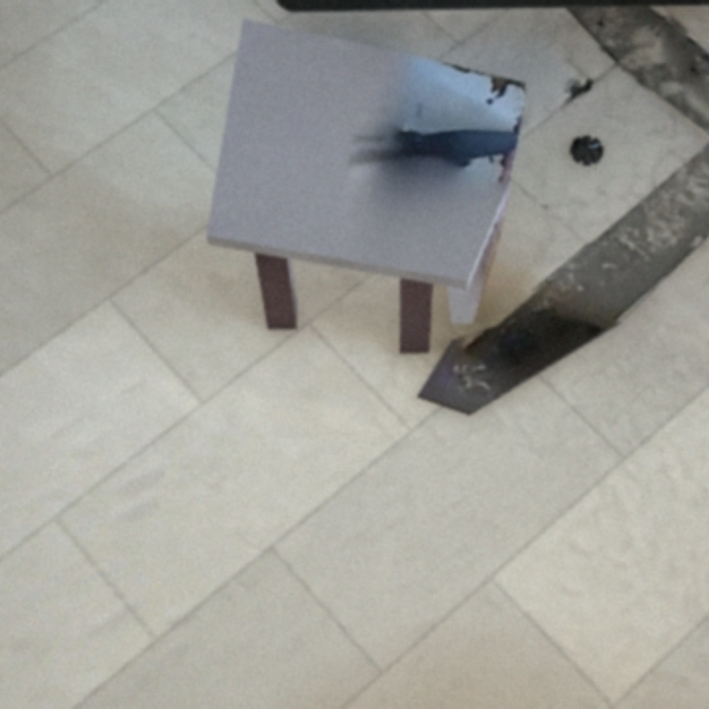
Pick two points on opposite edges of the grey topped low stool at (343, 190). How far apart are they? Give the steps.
Real size: about 24.1 cm
Opposite edges: (219, 166), (503, 221)
Size in the image = sqrt((503 - 219)^2 + (221 - 166)^2) = 289 px
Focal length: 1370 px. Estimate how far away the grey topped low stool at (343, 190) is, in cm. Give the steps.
Depth = focal length * real size / size in the image = 1370 * 24.1 / 289 = 114.2 cm
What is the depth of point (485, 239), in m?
1.103
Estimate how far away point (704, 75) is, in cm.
144.1
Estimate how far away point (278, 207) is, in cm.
112.2
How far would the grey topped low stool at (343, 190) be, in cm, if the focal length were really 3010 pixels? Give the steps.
Depth = focal length * real size / size in the image = 3010 * 24.1 / 289 = 251.0 cm
